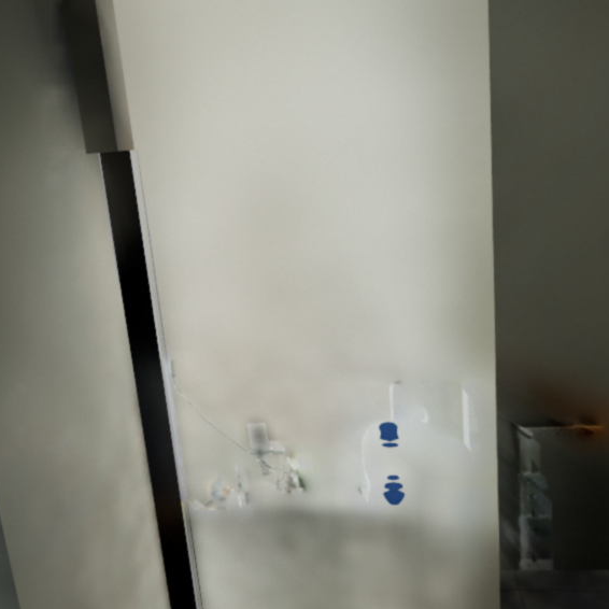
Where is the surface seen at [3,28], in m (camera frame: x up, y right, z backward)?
(0.737, -0.803, -1.763)

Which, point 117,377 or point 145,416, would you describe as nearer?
point 117,377

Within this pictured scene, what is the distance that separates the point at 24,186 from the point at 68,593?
1.182 m

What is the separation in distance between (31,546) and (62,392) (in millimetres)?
430

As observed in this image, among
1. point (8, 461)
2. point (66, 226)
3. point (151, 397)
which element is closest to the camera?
point (8, 461)

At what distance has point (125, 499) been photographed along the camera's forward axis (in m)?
2.369

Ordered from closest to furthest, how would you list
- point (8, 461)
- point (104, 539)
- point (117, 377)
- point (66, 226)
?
point (8, 461)
point (66, 226)
point (104, 539)
point (117, 377)

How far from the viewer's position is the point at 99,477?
86.01 inches

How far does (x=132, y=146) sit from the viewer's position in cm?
230.3

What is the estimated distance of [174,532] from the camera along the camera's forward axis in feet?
8.694

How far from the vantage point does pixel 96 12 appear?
207.2 cm

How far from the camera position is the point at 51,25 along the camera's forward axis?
6.583ft

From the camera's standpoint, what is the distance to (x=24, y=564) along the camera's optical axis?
1.751m

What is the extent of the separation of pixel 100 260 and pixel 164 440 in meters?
0.747

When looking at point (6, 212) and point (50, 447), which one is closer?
point (6, 212)

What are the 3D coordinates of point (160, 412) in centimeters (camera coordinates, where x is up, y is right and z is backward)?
(-41.0, -54.6, -252.0)

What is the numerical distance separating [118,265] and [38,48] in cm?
76.8

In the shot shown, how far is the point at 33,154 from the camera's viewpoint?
1.881 metres

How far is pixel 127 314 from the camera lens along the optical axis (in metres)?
2.434

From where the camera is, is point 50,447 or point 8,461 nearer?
point 8,461

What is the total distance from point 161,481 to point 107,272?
86.3cm

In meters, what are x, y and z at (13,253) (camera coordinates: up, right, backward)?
(0.136, -0.773, -1.763)

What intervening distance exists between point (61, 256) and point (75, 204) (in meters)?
0.199
